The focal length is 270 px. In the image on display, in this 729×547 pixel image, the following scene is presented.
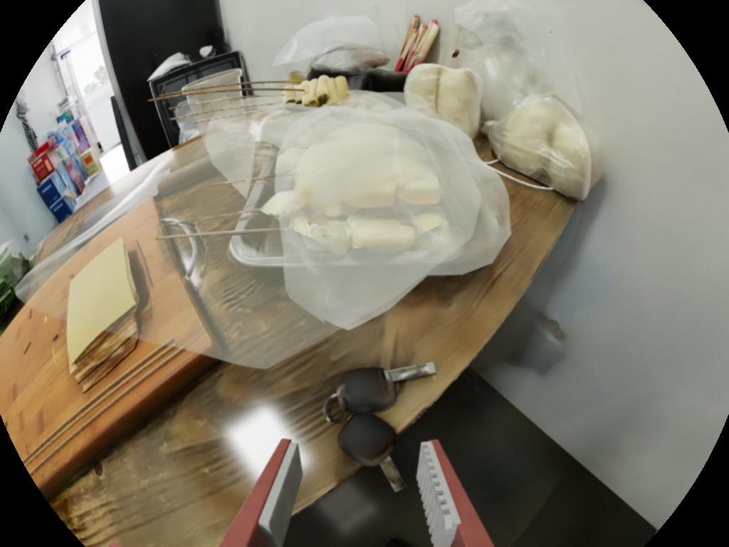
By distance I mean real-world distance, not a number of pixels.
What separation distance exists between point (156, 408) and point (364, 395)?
14.2 cm

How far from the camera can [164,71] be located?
0.69m

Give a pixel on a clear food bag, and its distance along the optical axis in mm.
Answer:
(540, 130), 249 mm

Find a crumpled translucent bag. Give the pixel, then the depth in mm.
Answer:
(323, 44), 364 mm

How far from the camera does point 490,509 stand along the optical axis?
535mm

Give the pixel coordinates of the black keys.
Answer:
(370,449)

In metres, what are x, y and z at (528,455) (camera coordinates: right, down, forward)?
(0.544, 0.603, 0.632)

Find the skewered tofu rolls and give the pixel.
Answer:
(321,92)

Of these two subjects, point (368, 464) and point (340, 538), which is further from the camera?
point (340, 538)

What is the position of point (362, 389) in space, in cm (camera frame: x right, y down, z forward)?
(-0.1, 6.4, 14.0)

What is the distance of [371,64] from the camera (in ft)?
1.23

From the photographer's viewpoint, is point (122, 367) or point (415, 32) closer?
point (122, 367)

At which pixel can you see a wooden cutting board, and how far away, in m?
(147, 399), 0.117 m

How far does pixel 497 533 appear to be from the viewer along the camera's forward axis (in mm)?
475

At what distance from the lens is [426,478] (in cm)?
7.1

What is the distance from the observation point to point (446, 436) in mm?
708

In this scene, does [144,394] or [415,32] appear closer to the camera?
[144,394]

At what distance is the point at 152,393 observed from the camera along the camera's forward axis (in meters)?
0.12

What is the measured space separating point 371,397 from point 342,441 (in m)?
0.03

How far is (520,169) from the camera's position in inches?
11.95

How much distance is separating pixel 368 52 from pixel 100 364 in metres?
0.57
